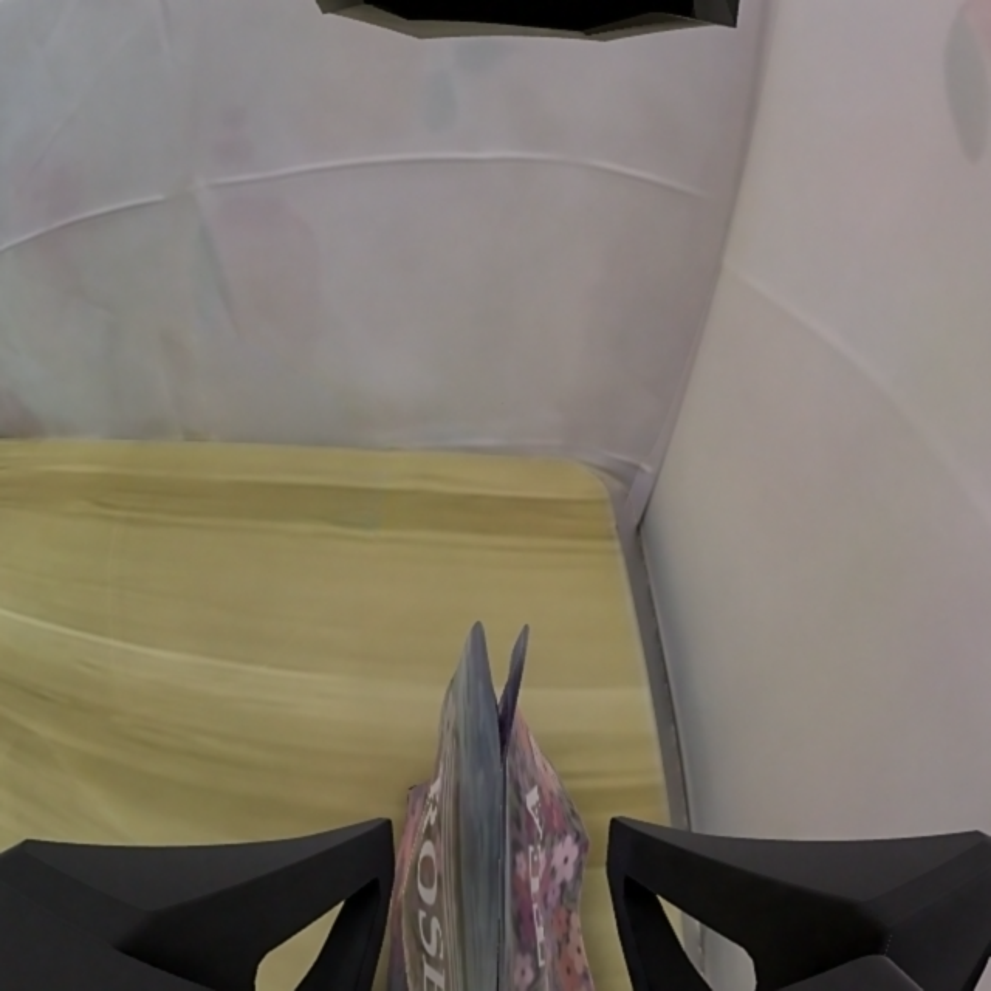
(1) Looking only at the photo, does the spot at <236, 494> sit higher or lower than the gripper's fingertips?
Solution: In the photo, the spot at <236, 494> appears higher than the gripper's fingertips.
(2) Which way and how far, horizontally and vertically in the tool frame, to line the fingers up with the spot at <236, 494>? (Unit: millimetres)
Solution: In the end effector's frame, pointing the fingers straight at the spot at <236, 494> calls for a shift of 179 millimeters to the left and 101 millimeters up.
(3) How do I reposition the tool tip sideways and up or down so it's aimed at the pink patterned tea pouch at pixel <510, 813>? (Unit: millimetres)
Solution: Translate 2 millimeters to the right and 3 millimeters up.
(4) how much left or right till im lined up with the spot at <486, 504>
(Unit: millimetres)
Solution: Looks like 7 millimeters to the left.
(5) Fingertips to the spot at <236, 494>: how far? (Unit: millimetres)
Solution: Something like 301 millimeters.
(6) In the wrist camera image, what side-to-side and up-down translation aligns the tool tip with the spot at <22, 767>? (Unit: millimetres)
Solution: 252 millimeters to the left and 63 millimeters down in the gripper's frame.
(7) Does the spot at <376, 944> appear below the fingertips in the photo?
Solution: Yes.
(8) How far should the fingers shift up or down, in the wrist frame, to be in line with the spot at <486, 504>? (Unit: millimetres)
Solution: Nudge it 96 millimeters up.
